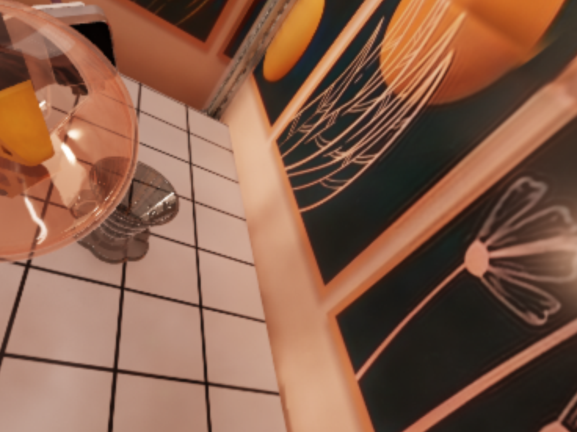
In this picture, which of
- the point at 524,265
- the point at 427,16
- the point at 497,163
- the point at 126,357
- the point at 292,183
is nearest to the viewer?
the point at 524,265

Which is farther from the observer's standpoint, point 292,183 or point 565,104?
point 292,183

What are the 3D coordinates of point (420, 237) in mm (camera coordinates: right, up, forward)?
(127, -21, 430)

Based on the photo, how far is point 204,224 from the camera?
64.2 cm

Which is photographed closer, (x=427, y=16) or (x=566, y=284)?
(x=566, y=284)

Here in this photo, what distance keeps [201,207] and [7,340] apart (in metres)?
0.350

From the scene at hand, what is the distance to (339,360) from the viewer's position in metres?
0.463

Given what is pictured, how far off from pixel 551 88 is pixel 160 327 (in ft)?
1.429

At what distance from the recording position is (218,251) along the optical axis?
619 mm

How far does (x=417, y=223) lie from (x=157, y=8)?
26.62 inches

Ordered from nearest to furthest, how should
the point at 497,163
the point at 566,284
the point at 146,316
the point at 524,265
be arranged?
the point at 566,284 → the point at 524,265 → the point at 497,163 → the point at 146,316

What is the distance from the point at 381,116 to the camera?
53.2cm

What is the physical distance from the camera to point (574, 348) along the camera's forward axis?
0.993ft

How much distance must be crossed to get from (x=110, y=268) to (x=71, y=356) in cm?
11.9

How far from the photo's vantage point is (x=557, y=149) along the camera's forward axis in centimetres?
35.4

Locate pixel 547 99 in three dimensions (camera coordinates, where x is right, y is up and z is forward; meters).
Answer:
(0.212, 0.096, 0.373)

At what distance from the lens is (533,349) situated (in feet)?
1.054

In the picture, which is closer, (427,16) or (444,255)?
(444,255)

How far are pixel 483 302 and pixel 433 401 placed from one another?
9.2 centimetres

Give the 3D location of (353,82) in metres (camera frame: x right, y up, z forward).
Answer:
(0.088, 0.184, 0.602)

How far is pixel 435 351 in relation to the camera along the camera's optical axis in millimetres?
380

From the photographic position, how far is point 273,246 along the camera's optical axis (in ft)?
2.083

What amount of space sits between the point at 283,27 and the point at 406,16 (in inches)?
14.28
